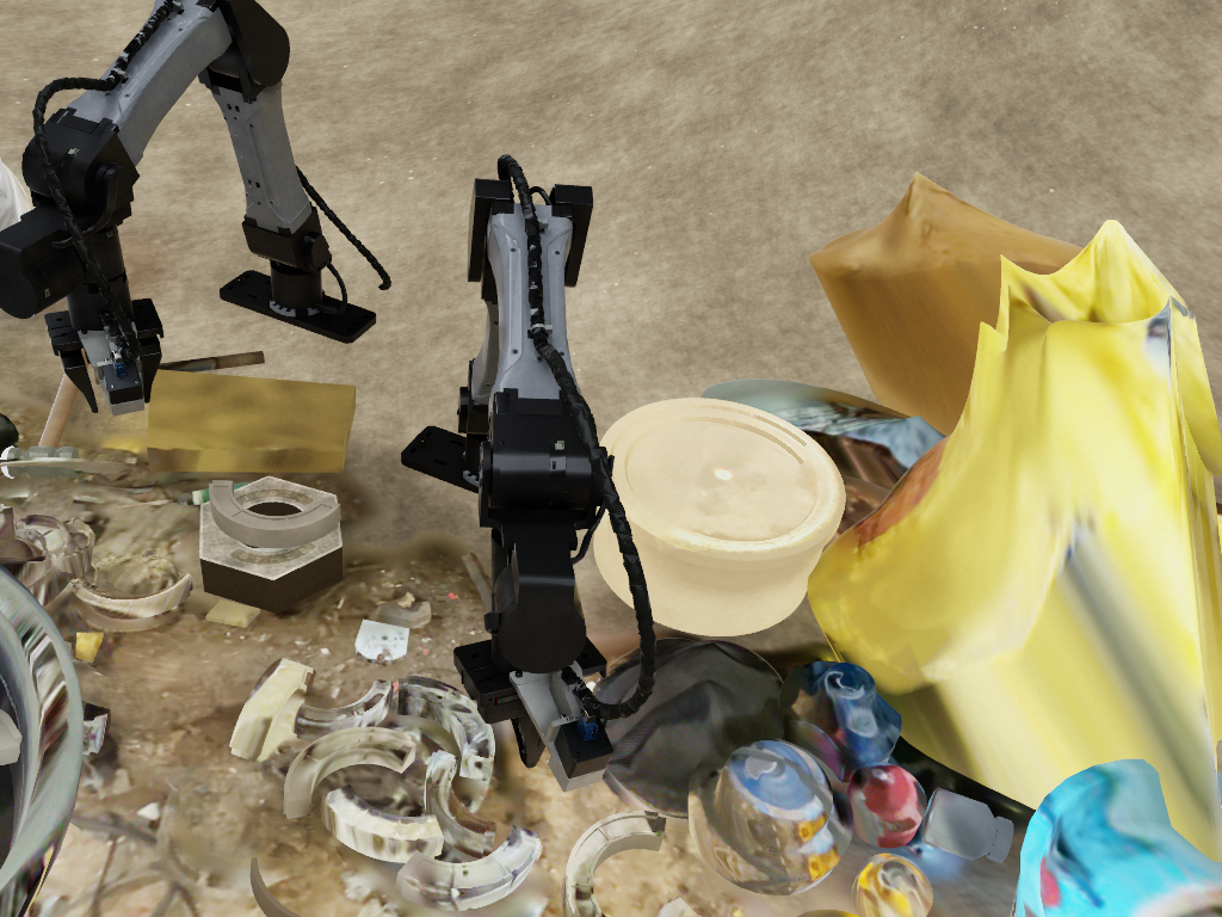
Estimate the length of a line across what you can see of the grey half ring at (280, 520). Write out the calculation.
Physical size ≈ 11.5 cm
Edges: (211, 508), (332, 530)
Apparent size = √((332 − 211)² + (530 − 508)²) = 123 px
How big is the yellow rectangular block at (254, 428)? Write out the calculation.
Physical size ≈ 21.4 cm
Edges: (148, 419), (349, 436)
Apparent size = √((349 − 148)² + (436 − 419)²) = 202 px
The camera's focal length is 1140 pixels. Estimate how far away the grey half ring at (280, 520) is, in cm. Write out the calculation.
Distance from the camera = focal length × physical size ÷ apparent size = 1140 × 11.5 ÷ 123 = 106.6 cm
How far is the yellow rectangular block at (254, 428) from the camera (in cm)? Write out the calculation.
Distance from the camera = focal length × physical size ÷ apparent size = 1140 × 21.4 ÷ 202 = 120.8 cm
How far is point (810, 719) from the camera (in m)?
1.013
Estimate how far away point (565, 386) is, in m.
0.705
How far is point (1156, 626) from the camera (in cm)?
82.6
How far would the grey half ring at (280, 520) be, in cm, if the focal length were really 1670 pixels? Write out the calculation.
Distance from the camera = focal length × physical size ÷ apparent size = 1670 × 11.5 ÷ 123 = 156.1 cm
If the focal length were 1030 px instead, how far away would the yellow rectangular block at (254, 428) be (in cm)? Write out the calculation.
Distance from the camera = focal length × physical size ÷ apparent size = 1030 × 21.4 ÷ 202 = 109.1 cm
